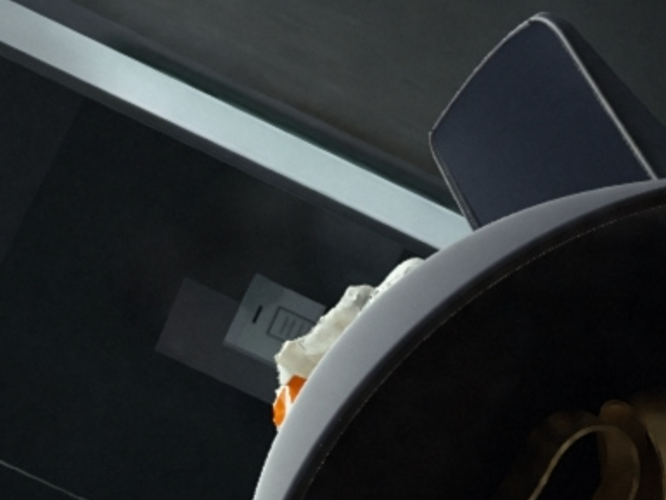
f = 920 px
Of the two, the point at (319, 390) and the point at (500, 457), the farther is the point at (500, 457).
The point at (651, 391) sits 215 mm from the camera.
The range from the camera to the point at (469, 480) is 227 mm.
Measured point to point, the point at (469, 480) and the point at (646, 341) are 55 mm apart.
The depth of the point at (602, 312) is 226 mm.
